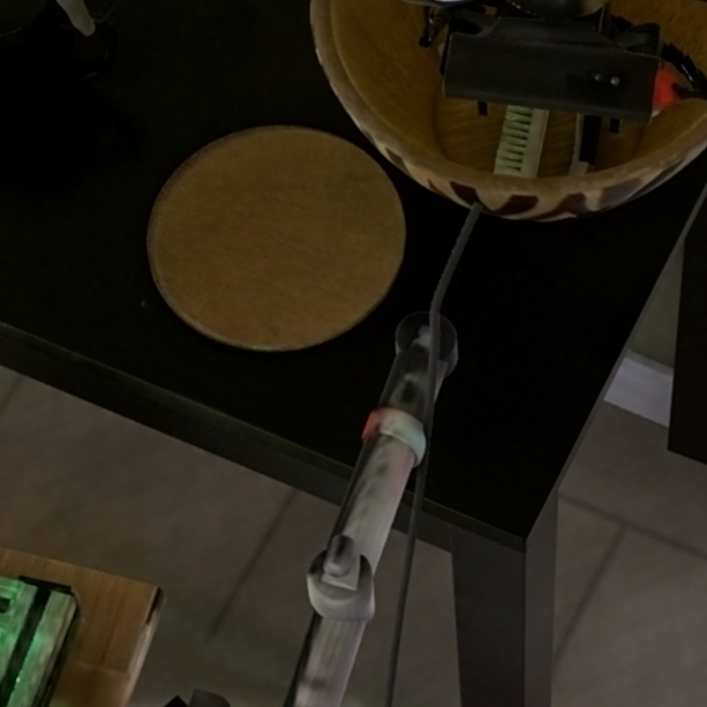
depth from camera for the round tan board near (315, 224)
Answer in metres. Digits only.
1.95
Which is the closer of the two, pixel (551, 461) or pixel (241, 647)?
pixel (551, 461)
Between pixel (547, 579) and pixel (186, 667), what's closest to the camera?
pixel (547, 579)
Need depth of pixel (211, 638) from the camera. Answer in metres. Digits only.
2.61
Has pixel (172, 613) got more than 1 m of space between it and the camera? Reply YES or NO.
YES
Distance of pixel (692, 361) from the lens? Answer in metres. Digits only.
2.51
